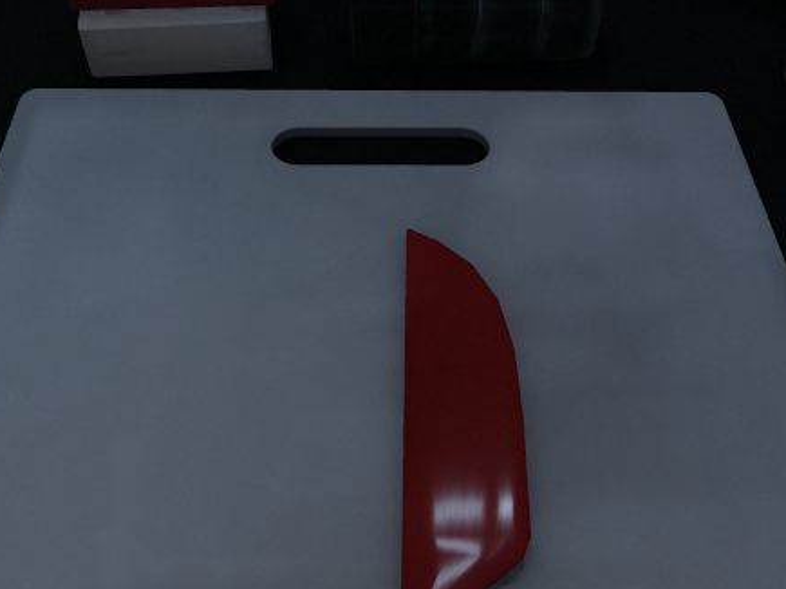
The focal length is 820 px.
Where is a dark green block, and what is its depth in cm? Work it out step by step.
Location: (423, 22)
Opposite edges: (349, 16), (607, 10)
Size in pixels = √((607 - 349)² + (16 - 10)²) = 258 px
Real size ≈ 10.3 cm
Distance from the camera = focal length × real size / size in pixels = 820 × 10.3 / 258 = 32.7 cm
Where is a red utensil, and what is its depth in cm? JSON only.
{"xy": [459, 506], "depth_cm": 22.3}
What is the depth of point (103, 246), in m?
0.28
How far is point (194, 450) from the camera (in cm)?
23.6
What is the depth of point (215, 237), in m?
0.28
